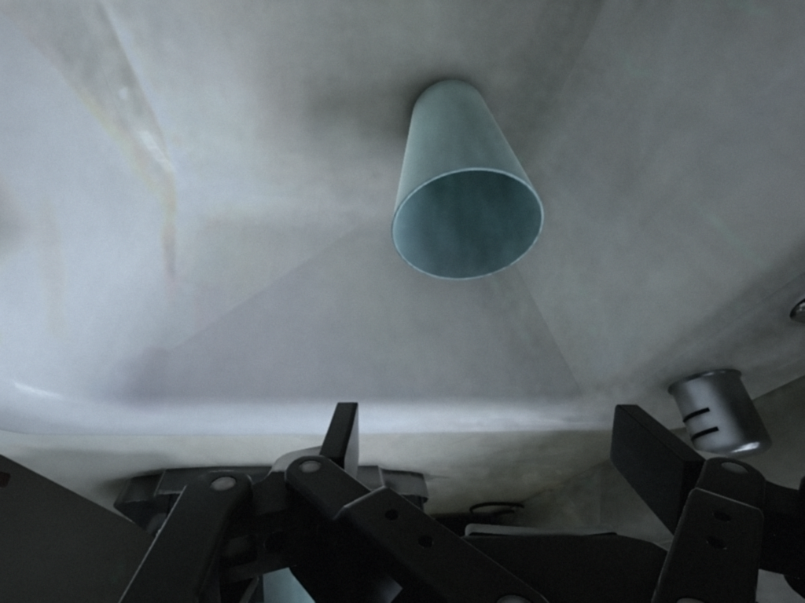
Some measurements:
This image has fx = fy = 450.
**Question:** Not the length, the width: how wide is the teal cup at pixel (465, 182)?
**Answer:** 8.2 cm.

